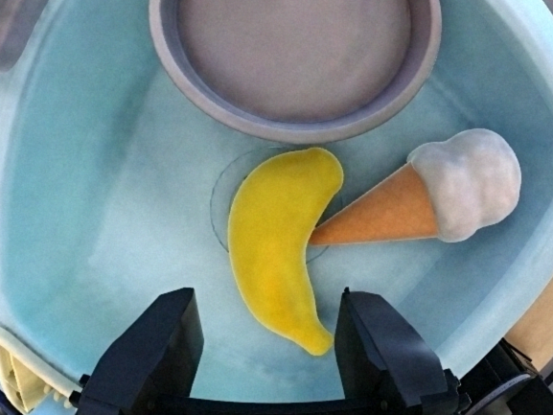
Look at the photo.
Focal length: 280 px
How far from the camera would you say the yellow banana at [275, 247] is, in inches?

3.7 inches.

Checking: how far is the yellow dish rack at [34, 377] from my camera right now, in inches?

4.2 inches.

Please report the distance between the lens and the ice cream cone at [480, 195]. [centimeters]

7.6 centimeters.

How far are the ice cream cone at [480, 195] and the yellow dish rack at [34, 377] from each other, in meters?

0.256 meters.

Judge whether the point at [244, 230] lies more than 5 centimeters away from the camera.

Yes.

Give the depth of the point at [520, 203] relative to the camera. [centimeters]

8.6 centimeters.

